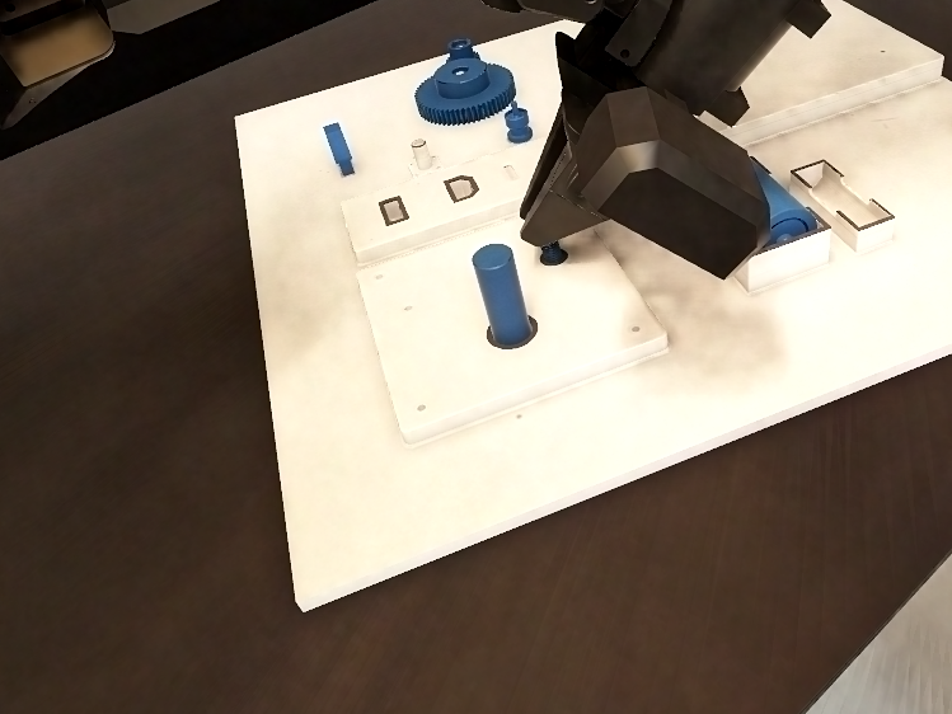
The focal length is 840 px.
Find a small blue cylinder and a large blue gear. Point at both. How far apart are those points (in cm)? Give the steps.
Small blue cylinder: at (510, 299), depth ≈ 32.6 cm
Large blue gear: at (496, 92), depth ≈ 50.7 cm
Difference across the image ≈ 13.0 cm
Depth difference = 50.7 − 32.6 = 18.1 cm
Distance = √(difference across the image² + depth difference²) = √(13.0² + 18.1²) = 22.3 cm
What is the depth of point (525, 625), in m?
0.266
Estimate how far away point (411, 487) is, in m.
0.306
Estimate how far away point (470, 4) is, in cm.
66.0
